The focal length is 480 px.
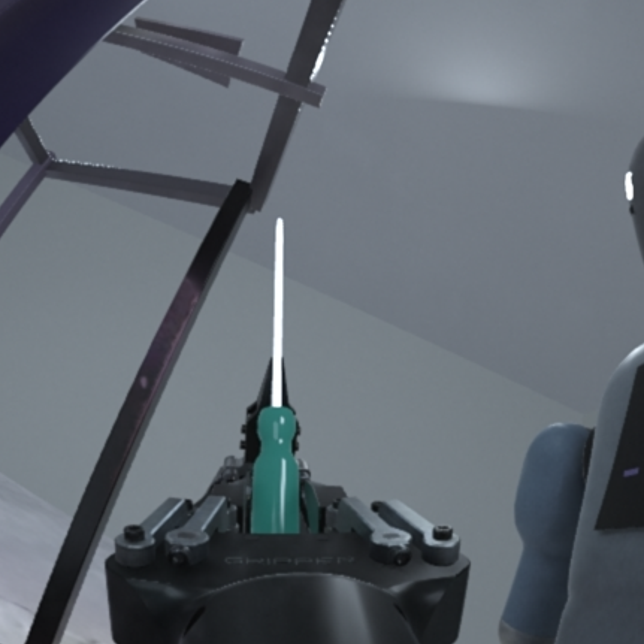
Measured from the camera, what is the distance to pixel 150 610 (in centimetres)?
8.8

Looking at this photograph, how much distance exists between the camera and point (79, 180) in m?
0.542

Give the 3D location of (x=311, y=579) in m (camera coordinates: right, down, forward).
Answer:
(-0.001, 0.047, 0.081)

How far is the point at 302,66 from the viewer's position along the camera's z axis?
0.316 meters

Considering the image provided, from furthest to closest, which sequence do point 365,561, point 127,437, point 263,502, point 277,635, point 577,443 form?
point 577,443
point 127,437
point 263,502
point 365,561
point 277,635

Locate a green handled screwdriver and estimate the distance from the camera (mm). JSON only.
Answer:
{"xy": [274, 519], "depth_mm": 204}

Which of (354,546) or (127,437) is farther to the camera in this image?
(127,437)

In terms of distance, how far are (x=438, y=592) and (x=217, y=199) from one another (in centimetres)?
46.0

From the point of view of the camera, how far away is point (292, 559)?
11.4 centimetres

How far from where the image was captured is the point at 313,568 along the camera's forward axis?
0.109 m

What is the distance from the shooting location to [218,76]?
0.358 metres

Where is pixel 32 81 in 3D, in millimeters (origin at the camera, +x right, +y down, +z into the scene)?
(-54, -46, 72)

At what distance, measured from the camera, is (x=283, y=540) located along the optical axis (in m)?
0.127

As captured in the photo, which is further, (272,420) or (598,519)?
(598,519)

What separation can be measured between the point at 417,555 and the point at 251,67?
1.112ft

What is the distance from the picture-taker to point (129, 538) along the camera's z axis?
10.1 centimetres

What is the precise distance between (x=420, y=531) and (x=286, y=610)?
0.201 ft

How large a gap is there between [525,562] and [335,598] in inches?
19.97
